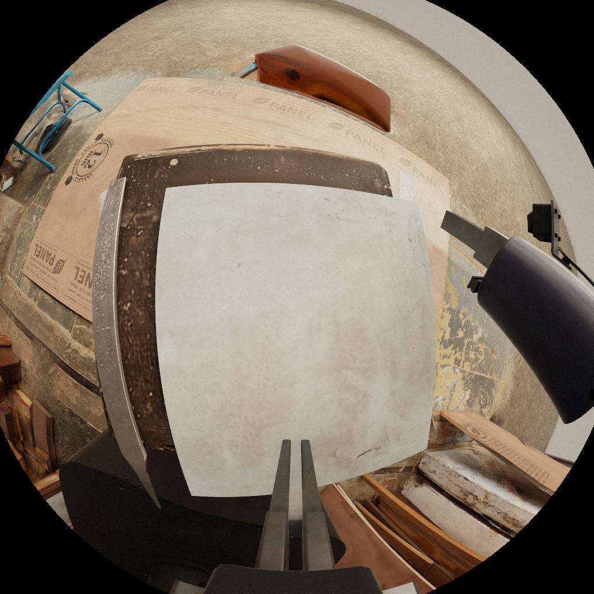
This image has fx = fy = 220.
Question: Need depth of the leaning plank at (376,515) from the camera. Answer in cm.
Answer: 51.8

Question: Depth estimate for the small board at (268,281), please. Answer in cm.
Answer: 15.9

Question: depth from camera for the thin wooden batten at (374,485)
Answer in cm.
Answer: 56.7

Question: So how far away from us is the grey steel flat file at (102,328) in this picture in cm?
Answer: 13.6

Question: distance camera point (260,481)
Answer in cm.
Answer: 14.1

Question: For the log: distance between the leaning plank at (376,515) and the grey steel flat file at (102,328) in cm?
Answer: 100.9

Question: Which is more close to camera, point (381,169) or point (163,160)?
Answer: point (163,160)

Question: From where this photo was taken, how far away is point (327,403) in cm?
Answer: 16.0

